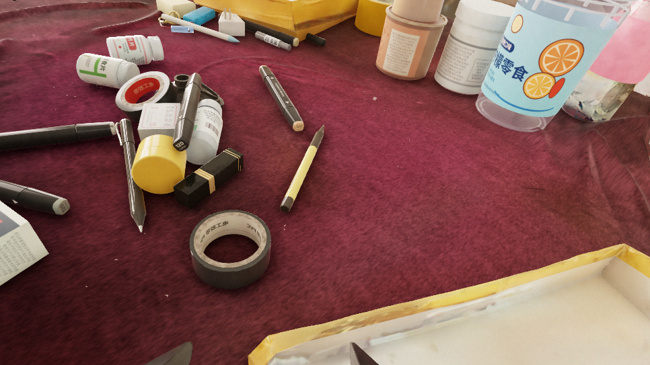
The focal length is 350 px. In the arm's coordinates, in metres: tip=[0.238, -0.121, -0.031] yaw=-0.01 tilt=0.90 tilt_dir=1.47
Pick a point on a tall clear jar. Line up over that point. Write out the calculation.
Tall clear jar: at (539, 47)
Where the gripper would land: below the image
Offset right in the image ≈ 0.269 m
Offset up in the image ≈ 0.337 m
Image right, in the arm's axes = (cos(yaw), sin(yaw)) = (cos(-0.01), sin(-0.01)) = (1.000, -0.010)
Image up, in the arm's axes = (-sin(yaw), cos(yaw)) = (0.010, 1.000)
Move = offset right * image right + offset up * image up = 0.269 * (1.000, -0.010) + 0.337 * (0.010, 1.000) = (0.272, 0.334) m
New position = tip + move = (0.238, -0.121) + (0.272, 0.334) = (0.510, 0.213) m
Length of the move = sqrt(0.272^2 + 0.334^2) = 0.431 m
Lined up already (within 0.02 m)? 0.431 >= 0.02, so no
